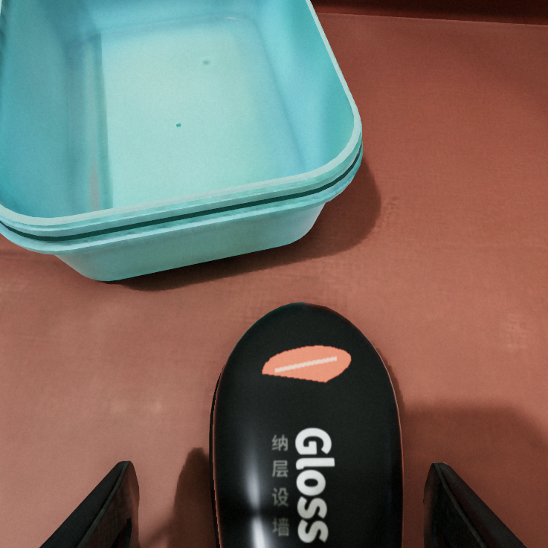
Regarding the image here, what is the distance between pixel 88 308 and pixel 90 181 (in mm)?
59

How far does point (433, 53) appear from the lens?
223 mm

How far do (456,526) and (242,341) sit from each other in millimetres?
67

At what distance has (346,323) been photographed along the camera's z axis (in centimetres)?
12.3

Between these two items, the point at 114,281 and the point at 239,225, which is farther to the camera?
the point at 114,281

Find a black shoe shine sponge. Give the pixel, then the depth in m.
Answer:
[274, 433], 0.107 m

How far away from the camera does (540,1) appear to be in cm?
22.3

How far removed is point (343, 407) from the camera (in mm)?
110

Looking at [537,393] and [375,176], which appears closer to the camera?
[537,393]

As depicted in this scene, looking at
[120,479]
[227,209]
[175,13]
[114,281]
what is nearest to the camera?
[120,479]

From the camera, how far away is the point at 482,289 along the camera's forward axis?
16.3 cm

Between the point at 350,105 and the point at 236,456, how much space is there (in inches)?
4.32

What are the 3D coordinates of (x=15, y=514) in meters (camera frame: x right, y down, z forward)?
(-0.080, 0.074, 0.130)

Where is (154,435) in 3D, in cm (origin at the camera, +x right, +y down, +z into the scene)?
(-4.0, 5.4, 14.0)

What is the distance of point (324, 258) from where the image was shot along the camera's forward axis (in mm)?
169

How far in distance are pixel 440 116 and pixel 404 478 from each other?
162 millimetres

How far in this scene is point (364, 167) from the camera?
189 mm

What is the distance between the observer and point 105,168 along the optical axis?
0.185 meters
